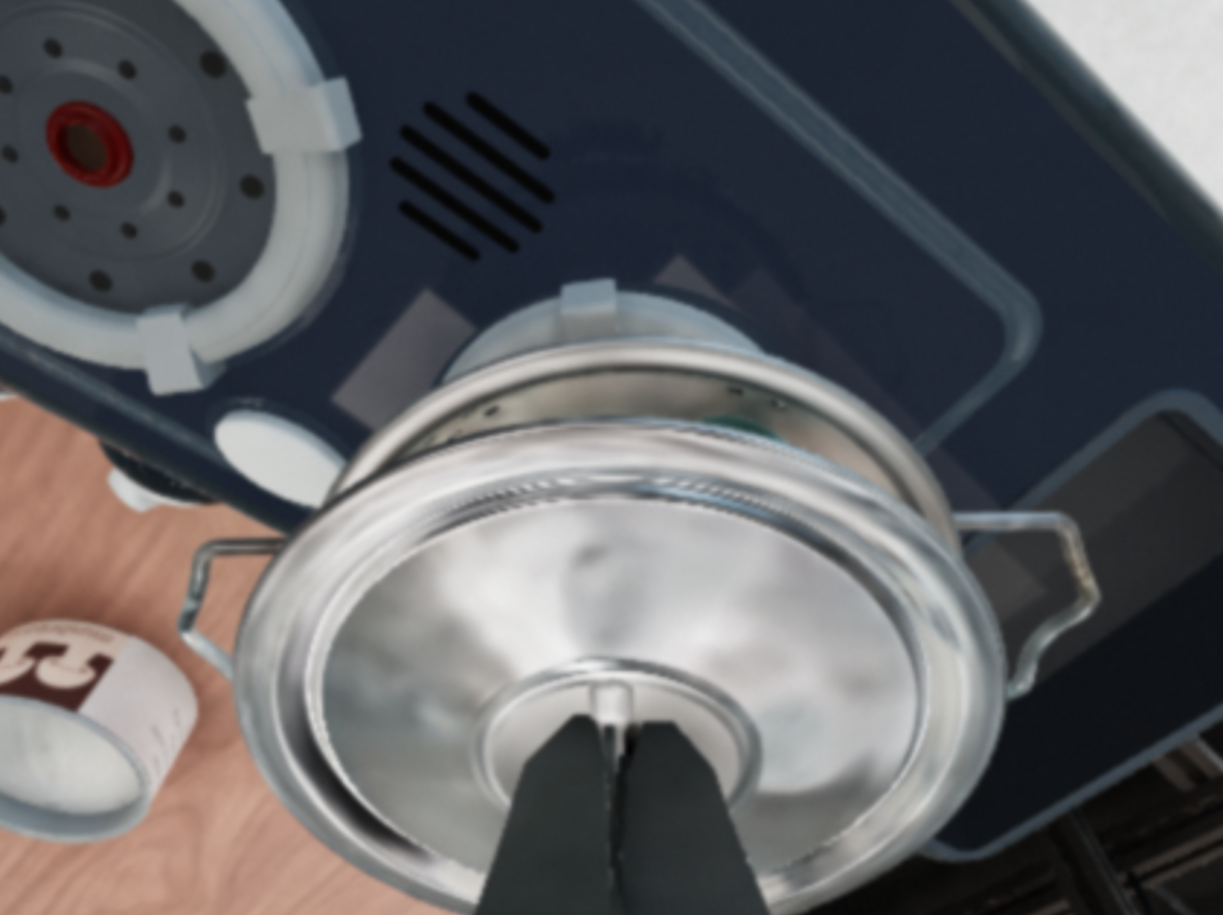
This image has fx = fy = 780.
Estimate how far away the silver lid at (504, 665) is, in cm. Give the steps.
True size ≈ 9.5 cm
Edge pixels: (232, 663), (1007, 670)
Size in the image = √((1007 - 232)² + (670 - 663)²) = 775 px
Depth = focal length · true size / size in the image = 780 · 9.5 / 775 = 9.6 cm
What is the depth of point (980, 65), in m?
0.127
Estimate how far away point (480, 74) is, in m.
0.126
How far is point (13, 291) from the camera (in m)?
0.137
